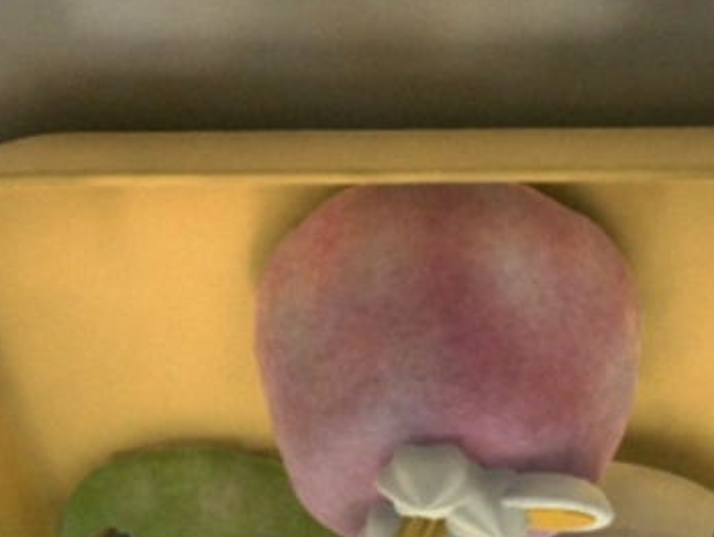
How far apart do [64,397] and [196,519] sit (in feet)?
0.092

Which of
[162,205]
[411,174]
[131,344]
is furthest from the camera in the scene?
[131,344]

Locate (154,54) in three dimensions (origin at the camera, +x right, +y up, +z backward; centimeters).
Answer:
(-2.4, 2.6, -15.9)

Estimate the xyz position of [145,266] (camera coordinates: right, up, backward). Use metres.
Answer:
(-0.029, 0.000, -0.181)

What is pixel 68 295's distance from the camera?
186 mm

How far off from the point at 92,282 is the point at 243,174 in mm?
44

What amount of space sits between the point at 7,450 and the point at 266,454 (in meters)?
0.041

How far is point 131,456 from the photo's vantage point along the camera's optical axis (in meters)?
0.214

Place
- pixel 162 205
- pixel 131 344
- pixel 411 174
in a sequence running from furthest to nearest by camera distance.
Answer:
pixel 131 344 → pixel 162 205 → pixel 411 174

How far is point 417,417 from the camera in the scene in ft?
0.495

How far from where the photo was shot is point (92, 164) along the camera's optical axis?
154 millimetres

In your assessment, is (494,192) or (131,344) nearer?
(494,192)

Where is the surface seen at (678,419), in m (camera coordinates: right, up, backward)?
(0.051, -0.024, -0.199)

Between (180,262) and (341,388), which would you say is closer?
(341,388)

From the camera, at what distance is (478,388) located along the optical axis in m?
0.150

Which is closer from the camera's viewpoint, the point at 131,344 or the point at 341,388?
the point at 341,388

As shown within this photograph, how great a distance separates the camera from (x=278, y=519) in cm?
20.5

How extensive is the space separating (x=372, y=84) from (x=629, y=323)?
0.150 feet

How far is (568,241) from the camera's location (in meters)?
0.162

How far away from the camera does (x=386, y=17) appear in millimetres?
153

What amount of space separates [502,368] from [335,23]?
0.045 m

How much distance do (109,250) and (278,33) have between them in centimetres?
4.2

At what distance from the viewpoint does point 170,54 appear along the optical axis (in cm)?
15.9
